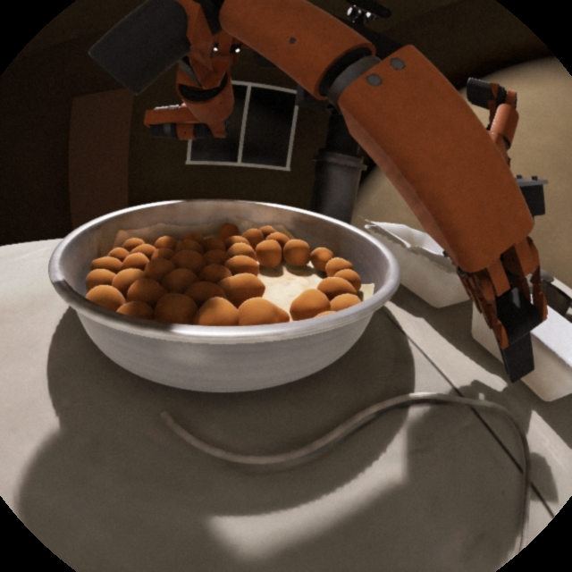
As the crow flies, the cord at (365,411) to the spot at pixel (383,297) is 5.8 cm.
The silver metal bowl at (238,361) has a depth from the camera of 9.0 cm.
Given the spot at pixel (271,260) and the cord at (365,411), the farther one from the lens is the spot at pixel (271,260).
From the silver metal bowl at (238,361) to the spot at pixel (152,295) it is 8.2 cm.
